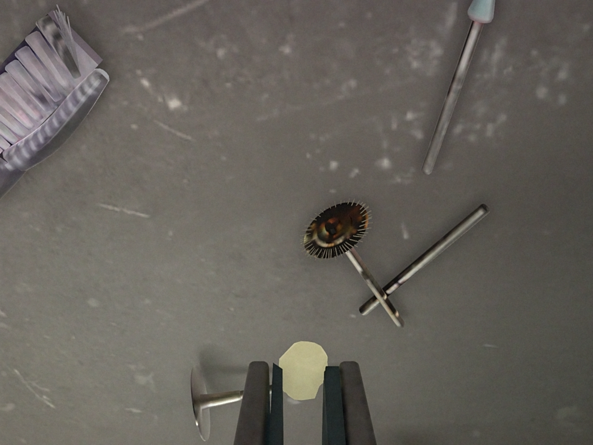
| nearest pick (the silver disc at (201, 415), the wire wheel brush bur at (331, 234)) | the wire wheel brush bur |
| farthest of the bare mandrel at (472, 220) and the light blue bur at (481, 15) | the bare mandrel |
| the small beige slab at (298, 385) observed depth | 0.13 m |
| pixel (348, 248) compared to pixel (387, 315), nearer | pixel (348, 248) |
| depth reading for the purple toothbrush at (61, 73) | 0.14 m |
